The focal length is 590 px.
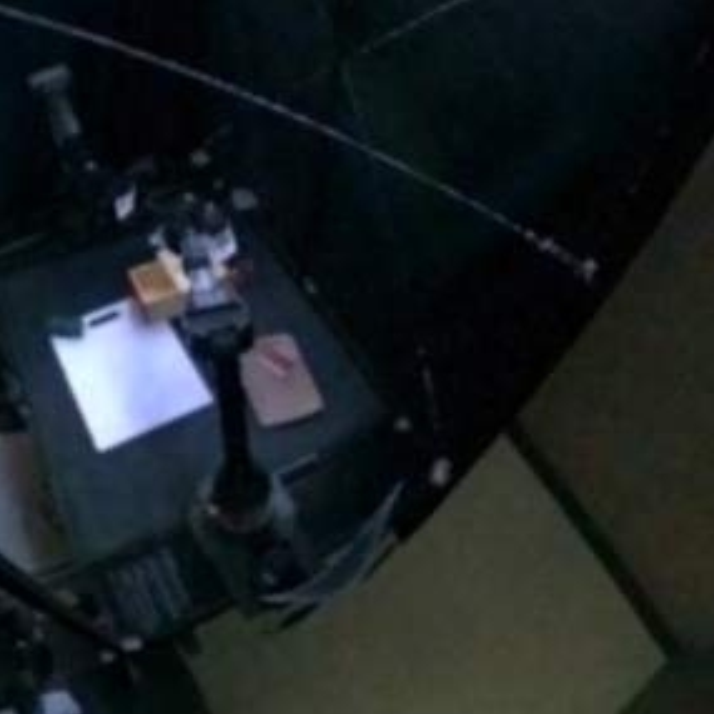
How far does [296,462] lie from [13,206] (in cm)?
108.3

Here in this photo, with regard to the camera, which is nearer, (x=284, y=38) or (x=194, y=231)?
(x=194, y=231)

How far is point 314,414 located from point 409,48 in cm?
78.4

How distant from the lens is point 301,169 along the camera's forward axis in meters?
1.257

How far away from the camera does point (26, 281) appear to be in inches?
52.82

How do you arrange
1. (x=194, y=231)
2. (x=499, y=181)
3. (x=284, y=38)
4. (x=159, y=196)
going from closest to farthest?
(x=499, y=181) < (x=194, y=231) < (x=284, y=38) < (x=159, y=196)

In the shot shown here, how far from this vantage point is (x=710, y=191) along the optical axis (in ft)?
3.952

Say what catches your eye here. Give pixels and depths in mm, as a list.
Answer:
- tray (261, 384): 1303 mm
- white cutting board (113, 382): 1228 mm

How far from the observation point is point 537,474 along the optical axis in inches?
85.72

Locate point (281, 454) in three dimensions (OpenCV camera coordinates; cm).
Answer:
(-15.7, 20.7, 122.0)

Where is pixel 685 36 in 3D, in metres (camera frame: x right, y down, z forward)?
(0.359, -0.330, 0.491)

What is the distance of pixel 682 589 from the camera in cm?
170.3

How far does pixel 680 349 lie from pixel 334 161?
105.7cm

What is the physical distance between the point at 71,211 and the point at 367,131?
83.4cm

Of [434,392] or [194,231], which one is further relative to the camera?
[434,392]

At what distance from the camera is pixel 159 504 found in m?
1.102

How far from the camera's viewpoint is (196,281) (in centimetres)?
93.0

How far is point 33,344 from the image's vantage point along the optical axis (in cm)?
124.5
